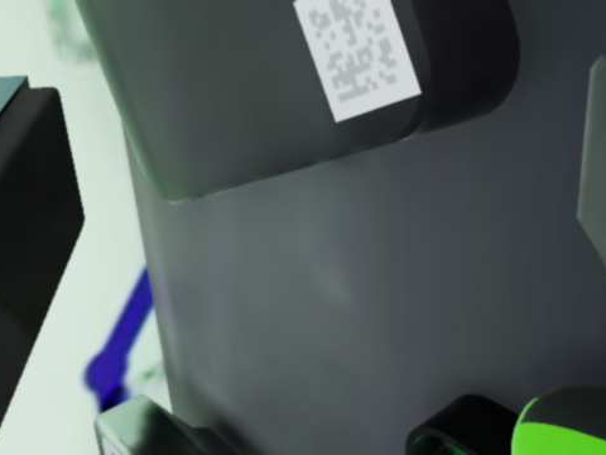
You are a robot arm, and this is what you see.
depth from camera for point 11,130 65 millimeters.
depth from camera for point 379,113 132 millimeters.
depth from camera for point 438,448 200 millimeters.
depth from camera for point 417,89 123 millimeters.
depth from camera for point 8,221 60 millimeters.
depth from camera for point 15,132 65 millimeters.
